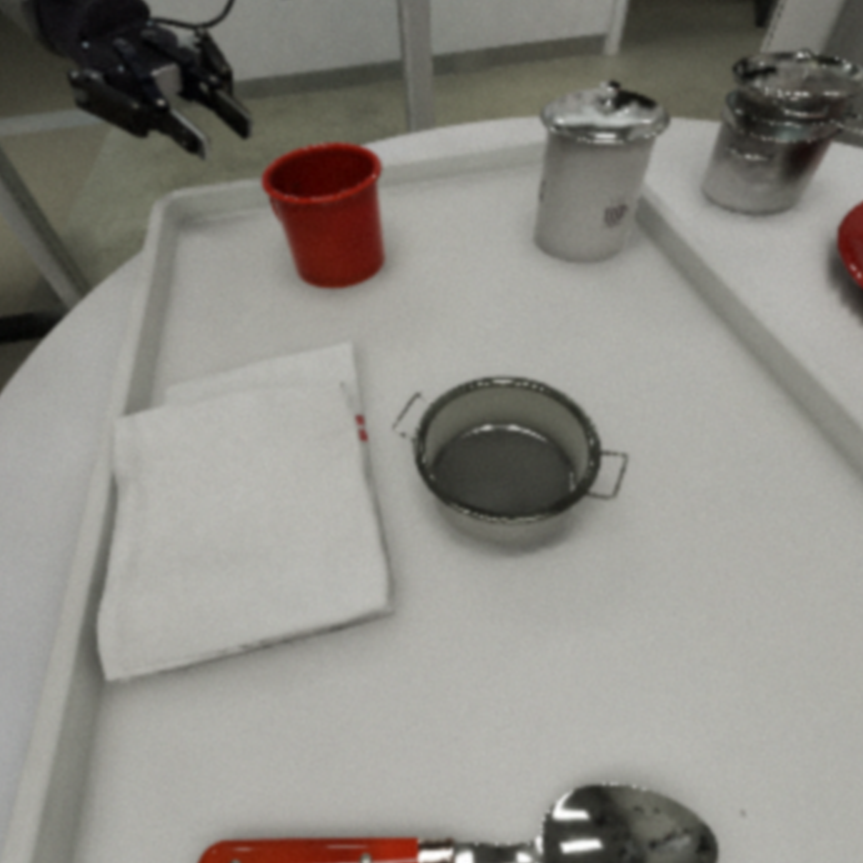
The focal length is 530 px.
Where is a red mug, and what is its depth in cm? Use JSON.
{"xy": [306, 206], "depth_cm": 38.5}
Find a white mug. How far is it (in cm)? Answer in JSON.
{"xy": [601, 211], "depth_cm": 41.0}
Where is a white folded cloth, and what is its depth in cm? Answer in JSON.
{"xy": [203, 476], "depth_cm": 30.7}
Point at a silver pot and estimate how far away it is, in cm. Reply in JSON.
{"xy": [519, 491], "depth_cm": 30.8}
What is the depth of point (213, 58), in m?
0.46
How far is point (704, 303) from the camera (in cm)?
40.3
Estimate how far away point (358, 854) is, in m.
0.20
